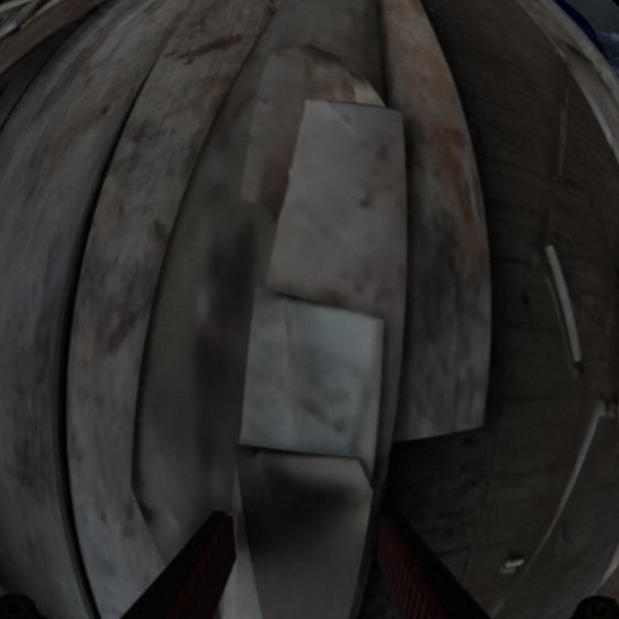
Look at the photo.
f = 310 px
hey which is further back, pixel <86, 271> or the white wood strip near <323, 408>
Pixel <86, 271>.

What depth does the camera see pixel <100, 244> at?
~130 mm.

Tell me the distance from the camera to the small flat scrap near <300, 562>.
~92 mm.

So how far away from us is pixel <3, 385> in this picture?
~113 mm.

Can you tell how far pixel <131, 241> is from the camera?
~131 mm.

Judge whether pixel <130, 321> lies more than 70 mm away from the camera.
Yes.

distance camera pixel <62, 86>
~156 mm.

